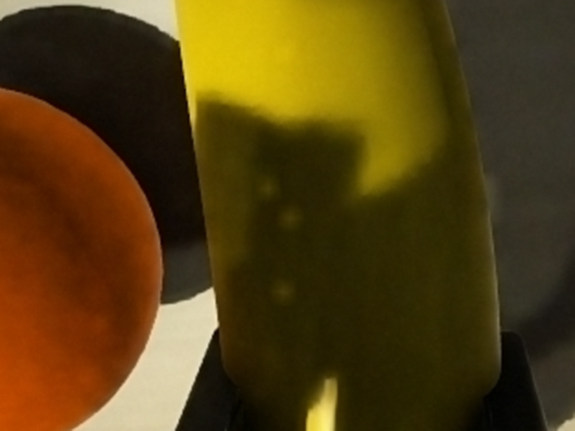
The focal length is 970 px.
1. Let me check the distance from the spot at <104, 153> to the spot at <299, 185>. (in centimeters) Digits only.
8.5
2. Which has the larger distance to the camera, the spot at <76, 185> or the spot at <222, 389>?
spot at <76, 185>
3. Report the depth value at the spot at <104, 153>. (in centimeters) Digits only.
18.7
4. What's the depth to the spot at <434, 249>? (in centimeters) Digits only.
11.2
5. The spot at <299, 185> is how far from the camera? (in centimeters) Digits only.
11.0
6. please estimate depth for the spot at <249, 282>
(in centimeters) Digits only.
11.6
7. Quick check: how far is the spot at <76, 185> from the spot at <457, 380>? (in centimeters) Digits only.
8.6
